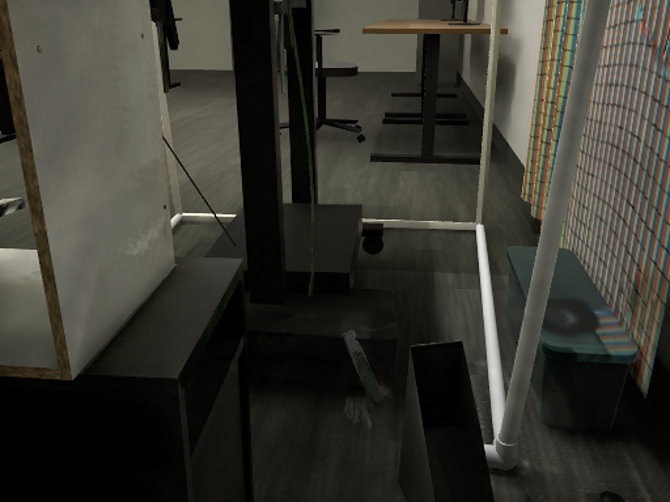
[request] Straight-line distance, the dark grey open container at column 435, row 447 to point column 102, row 150 in millimetres? Answer in JSON.
[reply] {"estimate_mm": 603}
[request] When you look at this picture and think about how far things are from the camera, which would you say is nearer, point column 390, row 337 or the dark grey open container at column 435, row 447? Answer in JSON.
[reply] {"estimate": "dark grey open container at column 435, row 447"}
[request] Judging from the image, how far is point column 522, row 337 from point column 390, row 337 in millimetres? Answer in JSON.
[reply] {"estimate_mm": 351}
[request] I need to know which is nearer the camera, point column 649, row 50 or point column 495, row 15. Answer in JSON.
[reply] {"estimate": "point column 649, row 50"}
[request] How far do you reckon point column 495, row 15 is from point column 41, row 297 in millimetres? Answer in JSON.
[reply] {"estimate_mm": 1910}
[request] Tell me which of point column 102, row 150 and point column 41, row 297 is more distant from the lens. Answer in JSON.
[reply] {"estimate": "point column 41, row 297"}
